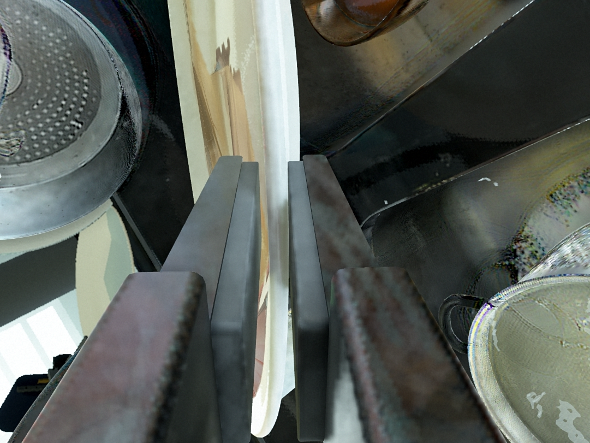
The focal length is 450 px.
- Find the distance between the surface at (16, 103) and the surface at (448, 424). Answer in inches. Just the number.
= 16.5
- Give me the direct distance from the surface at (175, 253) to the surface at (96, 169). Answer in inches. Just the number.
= 14.5
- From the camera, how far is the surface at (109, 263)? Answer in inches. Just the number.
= 16.9
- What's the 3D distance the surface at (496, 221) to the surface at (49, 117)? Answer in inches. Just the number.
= 16.4
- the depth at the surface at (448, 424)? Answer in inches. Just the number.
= 1.0
